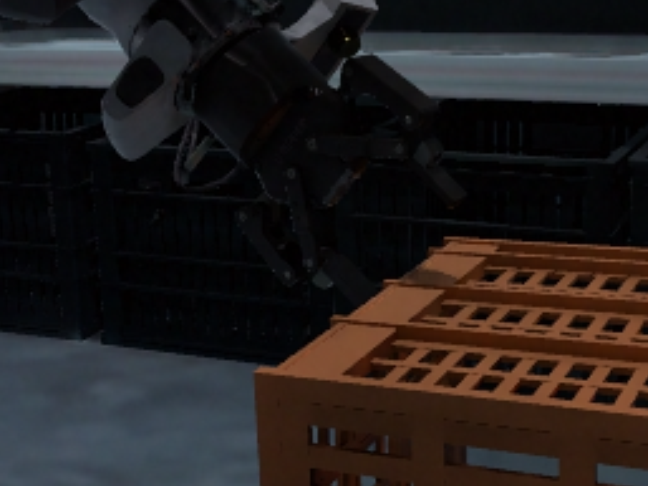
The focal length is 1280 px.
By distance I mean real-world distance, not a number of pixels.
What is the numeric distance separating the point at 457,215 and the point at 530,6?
31.9cm

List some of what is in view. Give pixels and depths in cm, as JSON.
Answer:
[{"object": "orange crate", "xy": [422, 298], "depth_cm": 74.0}]

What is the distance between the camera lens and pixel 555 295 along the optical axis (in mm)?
725

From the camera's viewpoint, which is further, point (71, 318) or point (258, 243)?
point (71, 318)

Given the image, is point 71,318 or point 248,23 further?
point 71,318

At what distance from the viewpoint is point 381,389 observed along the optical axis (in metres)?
0.598

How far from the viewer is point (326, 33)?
0.846 metres

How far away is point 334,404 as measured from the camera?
61.1 centimetres

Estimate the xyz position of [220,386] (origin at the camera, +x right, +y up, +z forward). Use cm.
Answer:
(-12.2, -17.0, 151.6)

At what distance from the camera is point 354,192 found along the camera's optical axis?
1.448 meters

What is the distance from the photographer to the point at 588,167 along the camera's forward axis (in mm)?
1325

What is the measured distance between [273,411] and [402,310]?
0.402 feet

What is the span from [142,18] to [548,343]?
32.4 centimetres

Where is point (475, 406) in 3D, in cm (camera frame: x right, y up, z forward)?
(6.8, -7.4, 57.9)

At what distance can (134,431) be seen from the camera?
1392 mm

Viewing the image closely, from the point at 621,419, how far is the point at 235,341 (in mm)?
1079

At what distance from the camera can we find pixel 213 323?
5.281ft
